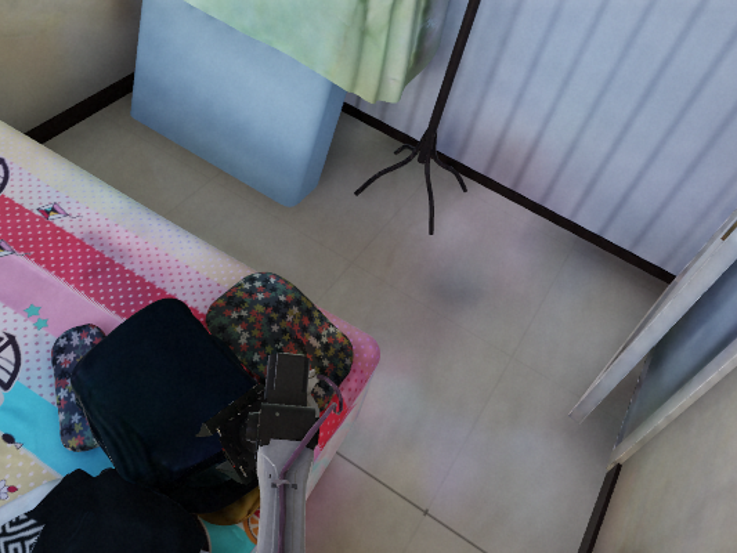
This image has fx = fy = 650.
Operator: What distance is the spot at x=369, y=210 from the camera at?
Robot: 2.37 m
Operator: I need to know if the spot at x=333, y=192 is closer than 2 m to the camera. Answer yes or no.
Robot: no
Operator: For this image, determine the depth of the spot at x=343, y=373.
Robot: 1.28 m
